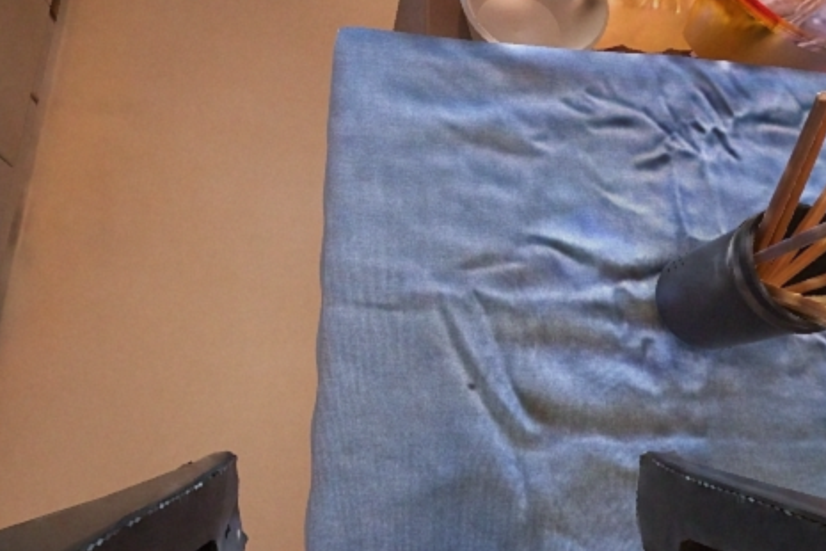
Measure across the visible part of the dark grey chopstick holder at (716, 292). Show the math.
Actual size ≈ 7.3 cm
Edges: (702, 245), (754, 342)
Size in the image = √((754 − 702)² + (342 − 245)²) = 110 px
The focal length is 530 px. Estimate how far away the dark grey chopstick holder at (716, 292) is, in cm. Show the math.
Depth = focal length × actual size ÷ size in the image = 530 × 7.3 ÷ 110 = 35.2 cm
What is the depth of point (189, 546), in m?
0.064
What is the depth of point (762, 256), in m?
0.306
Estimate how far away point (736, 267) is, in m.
0.332
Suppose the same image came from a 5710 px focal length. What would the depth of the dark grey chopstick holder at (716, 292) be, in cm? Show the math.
Depth = focal length × actual size ÷ size in the image = 5710 × 7.3 ÷ 110 = 378.9 cm
